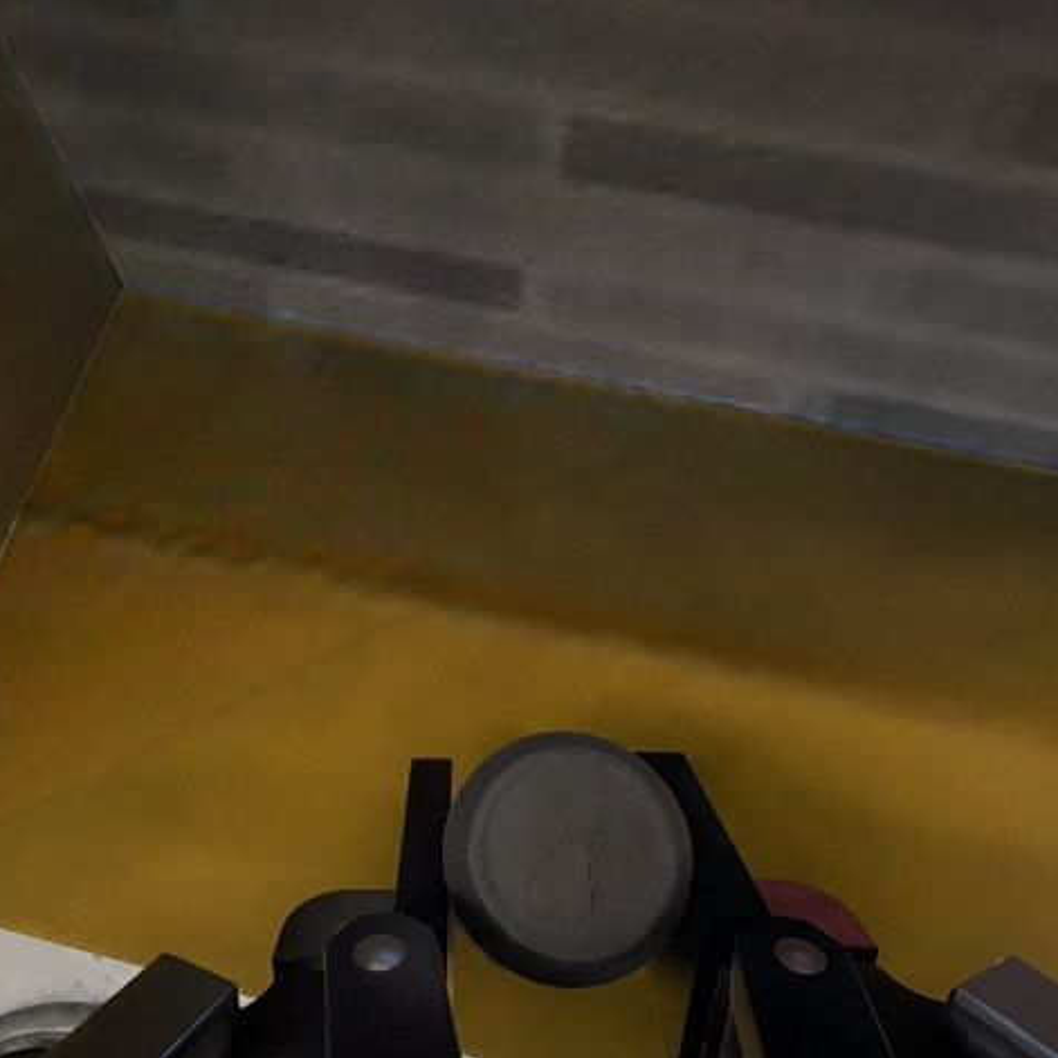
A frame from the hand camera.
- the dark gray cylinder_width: 0.027 m
